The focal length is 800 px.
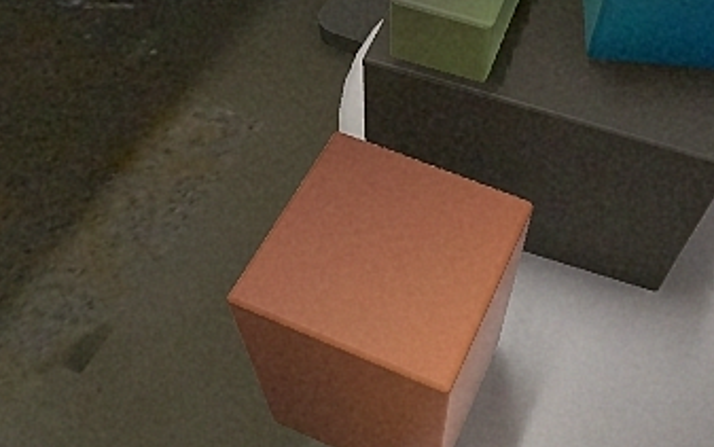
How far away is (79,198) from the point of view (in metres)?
0.91

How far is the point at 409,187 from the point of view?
0.353ft

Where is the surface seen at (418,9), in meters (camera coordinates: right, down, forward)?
(0.009, -0.031, 0.118)

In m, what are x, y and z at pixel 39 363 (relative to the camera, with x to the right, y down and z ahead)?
(-0.300, 0.135, 0.799)

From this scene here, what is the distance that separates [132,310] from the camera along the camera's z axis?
827 mm

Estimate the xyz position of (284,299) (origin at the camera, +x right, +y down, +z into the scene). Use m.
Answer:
(-0.009, 0.009, 0.099)

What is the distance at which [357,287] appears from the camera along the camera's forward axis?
0.327 feet

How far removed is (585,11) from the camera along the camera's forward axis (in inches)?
5.11

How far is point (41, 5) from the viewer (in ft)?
3.52

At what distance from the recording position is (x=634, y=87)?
123 mm

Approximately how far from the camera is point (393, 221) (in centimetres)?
10.5

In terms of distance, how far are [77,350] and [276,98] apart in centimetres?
36.8

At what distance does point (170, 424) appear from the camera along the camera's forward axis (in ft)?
2.49
